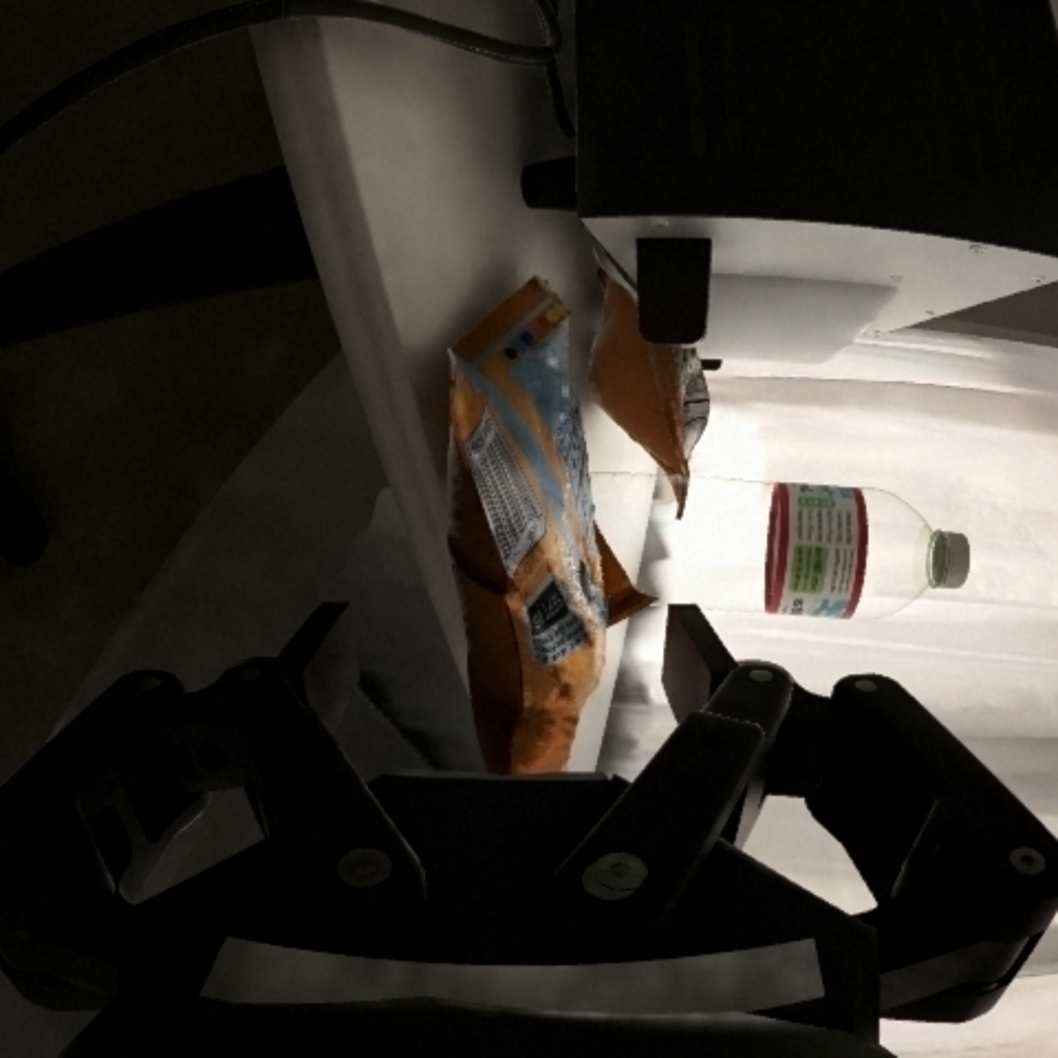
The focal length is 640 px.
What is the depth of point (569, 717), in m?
0.156
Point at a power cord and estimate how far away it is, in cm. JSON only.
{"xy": [206, 27], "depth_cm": 7.3}
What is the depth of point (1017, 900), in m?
0.046
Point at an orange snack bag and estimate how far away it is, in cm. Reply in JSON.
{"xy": [633, 375], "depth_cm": 28.9}
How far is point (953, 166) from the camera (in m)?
0.143
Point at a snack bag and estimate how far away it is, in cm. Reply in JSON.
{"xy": [523, 611], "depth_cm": 12.6}
